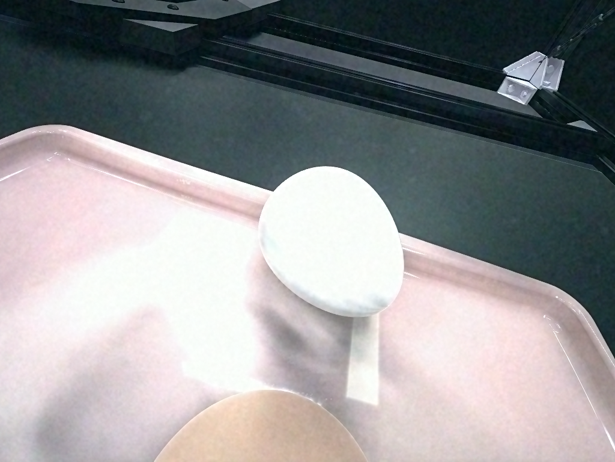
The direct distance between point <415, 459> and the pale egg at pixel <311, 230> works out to 0.06 m.
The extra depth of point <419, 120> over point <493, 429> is 0.16 m.
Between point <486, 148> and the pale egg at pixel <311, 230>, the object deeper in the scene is point <486, 148>.
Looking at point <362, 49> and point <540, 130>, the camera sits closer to point <540, 130>.
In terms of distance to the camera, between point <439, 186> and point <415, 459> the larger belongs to point <439, 186>.
